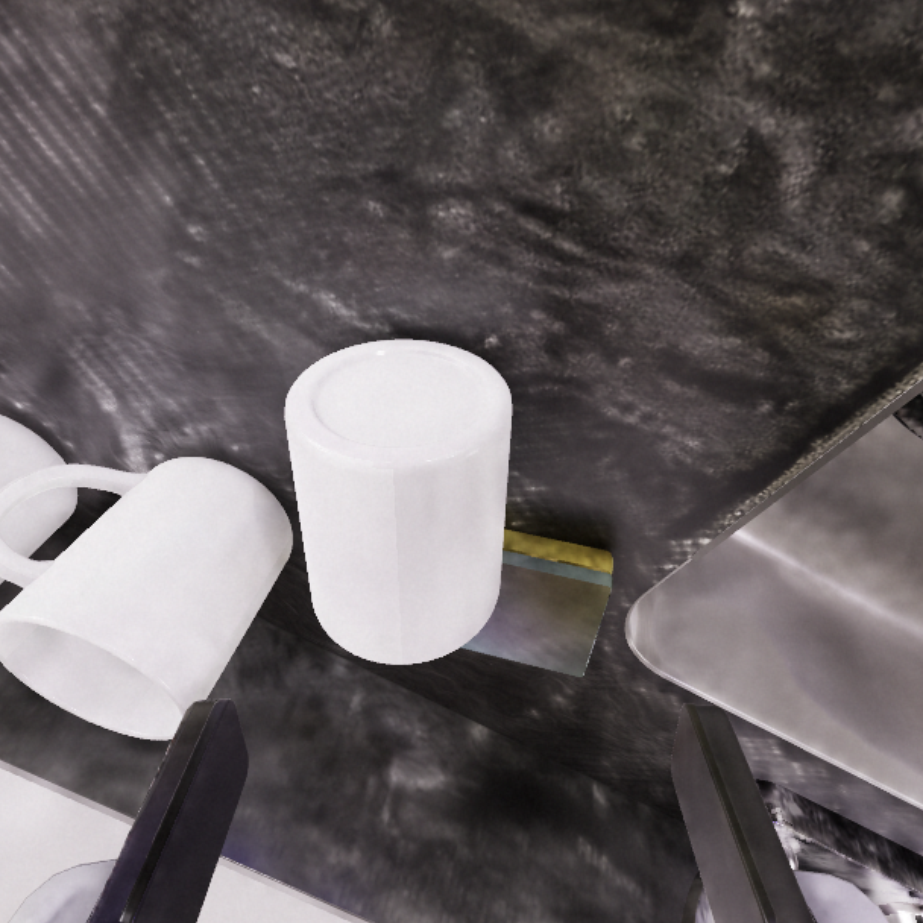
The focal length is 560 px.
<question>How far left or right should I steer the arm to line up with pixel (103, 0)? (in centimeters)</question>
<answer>I'd say 9.9 cm left.</answer>
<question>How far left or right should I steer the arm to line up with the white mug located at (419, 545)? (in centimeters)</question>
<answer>I'd say 1.2 cm left.</answer>
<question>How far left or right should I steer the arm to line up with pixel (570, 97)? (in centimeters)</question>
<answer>I'd say 2.8 cm right.</answer>
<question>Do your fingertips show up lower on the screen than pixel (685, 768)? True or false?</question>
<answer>False.</answer>
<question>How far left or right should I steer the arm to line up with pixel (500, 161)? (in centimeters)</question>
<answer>I'd say 1.1 cm right.</answer>
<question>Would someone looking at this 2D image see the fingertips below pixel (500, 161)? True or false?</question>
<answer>True.</answer>
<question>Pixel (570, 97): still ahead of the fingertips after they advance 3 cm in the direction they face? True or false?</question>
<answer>True.</answer>
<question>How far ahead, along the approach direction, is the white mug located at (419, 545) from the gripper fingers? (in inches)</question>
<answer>Looks like 1.5 in.</answer>
